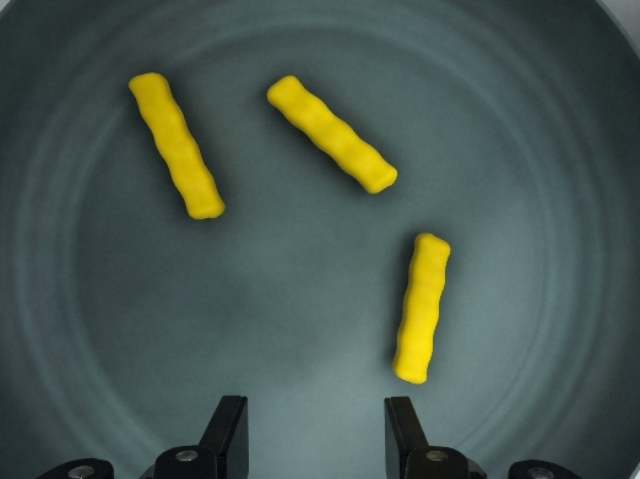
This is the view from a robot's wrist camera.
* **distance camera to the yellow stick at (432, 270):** 20 centimeters
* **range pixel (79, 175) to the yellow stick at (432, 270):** 13 centimeters
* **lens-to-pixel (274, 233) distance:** 22 centimeters
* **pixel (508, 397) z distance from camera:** 22 centimeters
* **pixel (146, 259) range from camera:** 22 centimeters
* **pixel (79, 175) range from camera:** 22 centimeters
